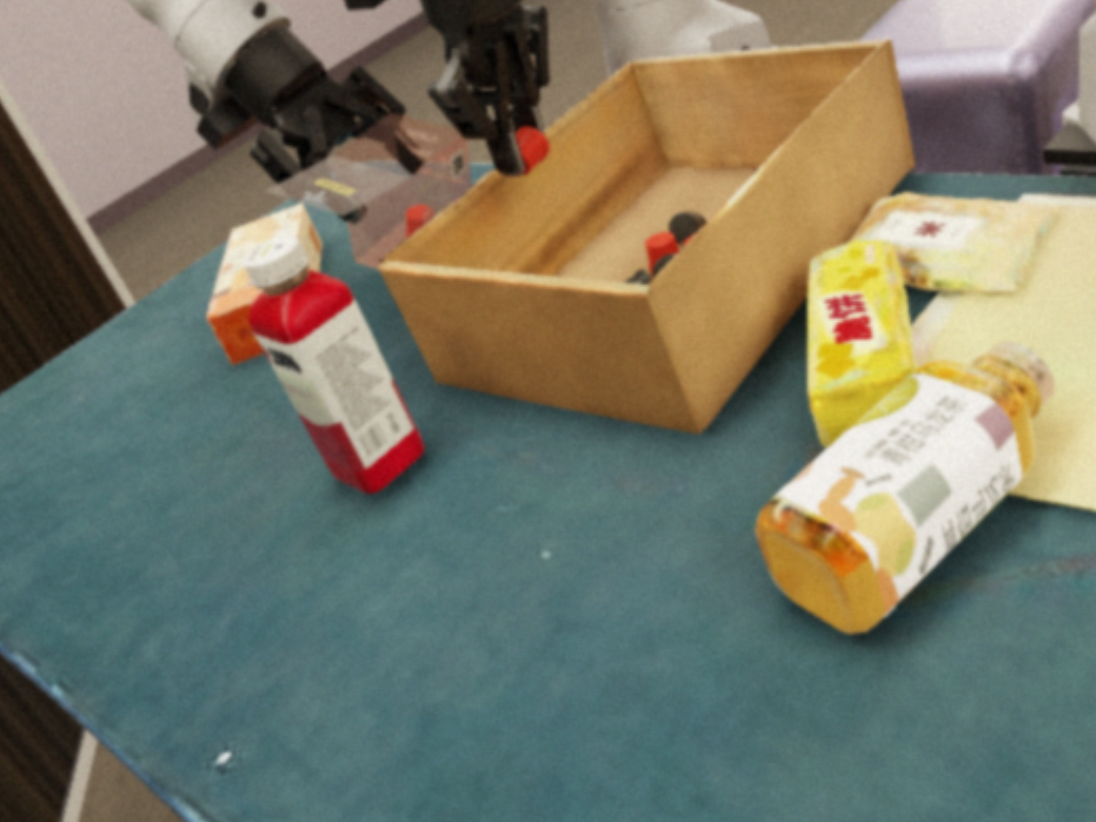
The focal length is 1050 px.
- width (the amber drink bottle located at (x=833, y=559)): 7 centimeters
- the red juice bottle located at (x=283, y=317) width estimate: 7 centimeters
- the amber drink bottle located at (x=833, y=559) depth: 49 centimeters
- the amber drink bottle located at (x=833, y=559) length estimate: 17 centimeters
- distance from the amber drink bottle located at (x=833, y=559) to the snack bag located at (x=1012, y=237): 34 centimeters
